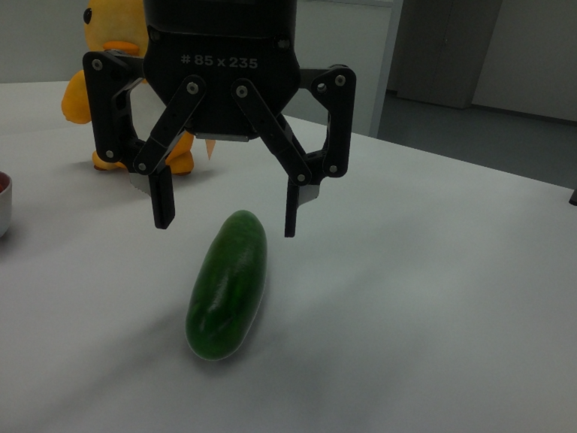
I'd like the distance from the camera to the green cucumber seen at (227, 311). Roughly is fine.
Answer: Approx. 8 inches.
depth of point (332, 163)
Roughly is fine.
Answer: Approx. 8 inches.
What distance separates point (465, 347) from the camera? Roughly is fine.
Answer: Approx. 10 inches.
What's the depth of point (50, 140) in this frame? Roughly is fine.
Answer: Approx. 23 inches.
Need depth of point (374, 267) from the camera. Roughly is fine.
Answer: Approx. 13 inches.
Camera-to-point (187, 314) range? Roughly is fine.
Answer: Approx. 9 inches.
